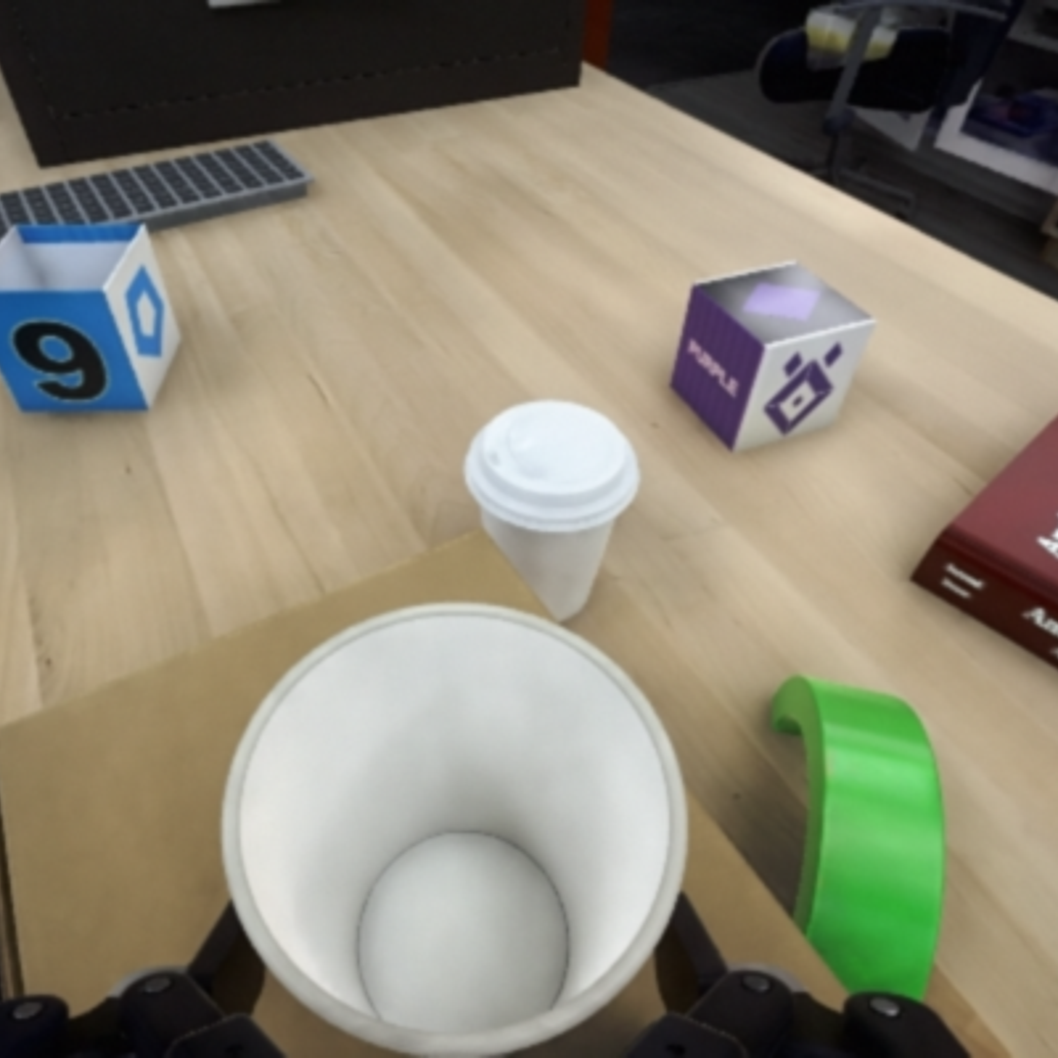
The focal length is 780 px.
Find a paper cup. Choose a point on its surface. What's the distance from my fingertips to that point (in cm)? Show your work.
Where the fingertips would meet: at (462, 908), depth ≈ 18.7 cm
Paper cup: at (400, 860), depth ≈ 23.9 cm
Forward = object depth - fingertip depth = 23.9 - 18.7 = 5.2 cm
Right of the fingertips ≈ -2.0 cm
Down from the fingertips ≈ 1.1 cm
Straight-line distance = sqrt(forward^2 + right^2 + down^2) = sqrt(5.2^2 + (-2.0)^2 + 1.1^2) = 5.7 cm
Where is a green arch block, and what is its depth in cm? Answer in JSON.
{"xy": [887, 892], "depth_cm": 26.3}
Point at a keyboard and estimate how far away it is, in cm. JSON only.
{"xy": [136, 204], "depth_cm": 72.2}
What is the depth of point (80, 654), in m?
0.40
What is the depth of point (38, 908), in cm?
23.9
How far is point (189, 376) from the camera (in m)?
0.57
